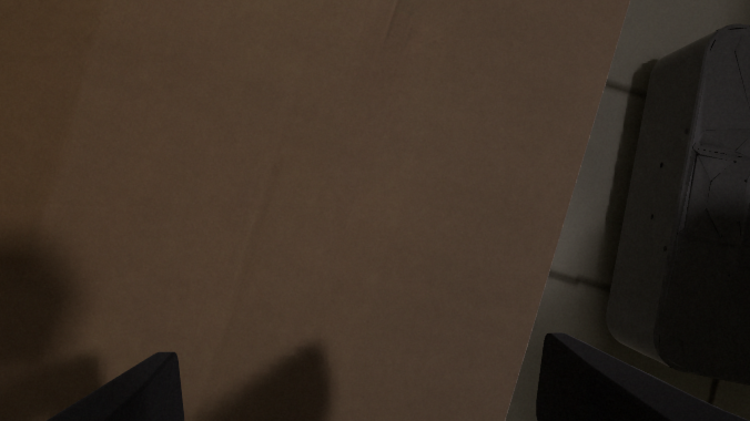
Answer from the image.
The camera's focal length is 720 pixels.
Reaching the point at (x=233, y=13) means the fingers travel 0.031 m left, 0.035 m up and 0.107 m forward.
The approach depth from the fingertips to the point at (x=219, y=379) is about 0.067 m.
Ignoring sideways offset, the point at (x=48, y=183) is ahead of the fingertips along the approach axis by 0.089 m.
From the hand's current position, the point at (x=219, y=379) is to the left.
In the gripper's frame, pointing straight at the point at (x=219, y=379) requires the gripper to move down.
